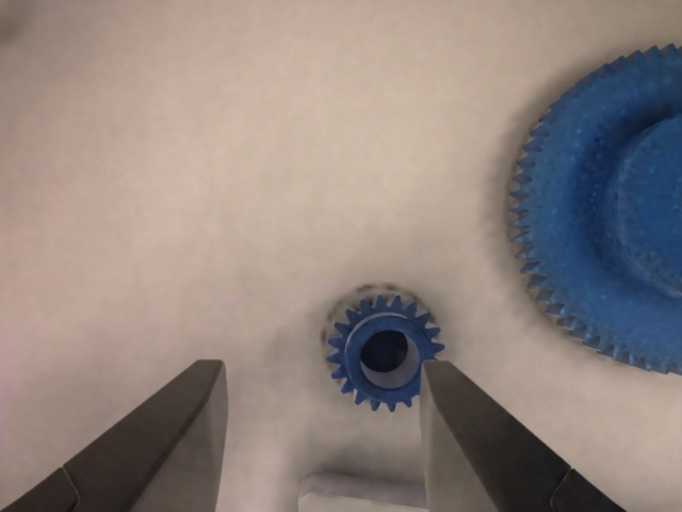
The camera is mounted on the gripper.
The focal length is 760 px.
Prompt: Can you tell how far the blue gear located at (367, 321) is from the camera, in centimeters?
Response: About 13.3 cm

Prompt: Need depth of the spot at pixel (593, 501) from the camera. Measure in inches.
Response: About 3.0 in

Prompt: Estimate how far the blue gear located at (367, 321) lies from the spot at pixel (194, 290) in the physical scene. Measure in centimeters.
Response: About 3.9 cm

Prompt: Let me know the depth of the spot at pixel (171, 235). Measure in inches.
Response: About 6.0 in

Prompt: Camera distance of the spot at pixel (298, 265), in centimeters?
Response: About 15.3 cm

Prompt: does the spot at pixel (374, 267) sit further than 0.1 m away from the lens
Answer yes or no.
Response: Yes

